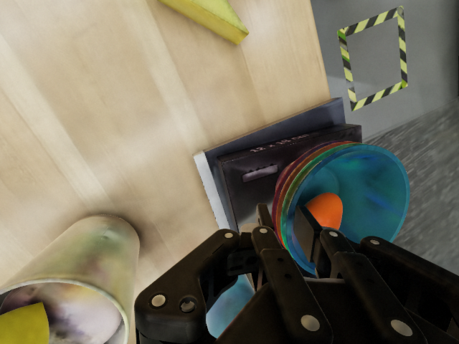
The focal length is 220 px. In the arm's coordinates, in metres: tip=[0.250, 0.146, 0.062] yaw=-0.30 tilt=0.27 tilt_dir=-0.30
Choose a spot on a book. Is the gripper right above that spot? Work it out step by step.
Book: pixel (208, 173)
Going straight down, the gripper lands at: (244, 181)
Offset right in the image ≈ -0.035 m
Offset up in the image ≈ 0.003 m
Image right, in the arm's axes = (cos(yaw), sin(yaw)) = (cos(-0.30), sin(-0.30)) = (0.955, -0.296)
Image up, in the arm's axes = (-sin(yaw), cos(yaw)) = (0.296, 0.955)
Move = offset right × image right + offset up × image up = -0.035 × (0.955, -0.296) + 0.003 × (0.296, 0.955) = (-0.033, 0.013) m
Goal = tip + move = (0.250, 0.146) + (-0.033, 0.013) = (0.217, 0.159) m
Distance to move = √((-0.033)² + 0.013²) = 0.035 m
Lined up (within 0.02 m)? 0.035 ≥ 0.02, so no
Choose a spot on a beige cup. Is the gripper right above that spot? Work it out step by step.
Beige cup: pixel (92, 246)
Going straight down, the gripper lands at: (244, 181)
Offset right in the image ≈ -0.145 m
Offset up in the image ≈ -0.043 m
Image right, in the arm's axes = (cos(yaw), sin(yaw)) = (cos(-0.30), sin(-0.30)) = (0.955, -0.296)
Image up, in the arm's axes = (-sin(yaw), cos(yaw)) = (0.296, 0.955)
Move = offset right × image right + offset up × image up = -0.145 × (0.955, -0.296) + (-0.043) × (0.296, 0.955) = (-0.151, 0.002) m
Goal = tip + move = (0.250, 0.146) + (-0.151, 0.002) = (0.099, 0.148) m
Distance to move = √((-0.151)² + 0.002²) = 0.151 m
Lined up (within 0.02 m)? 0.151 ≥ 0.02, so no
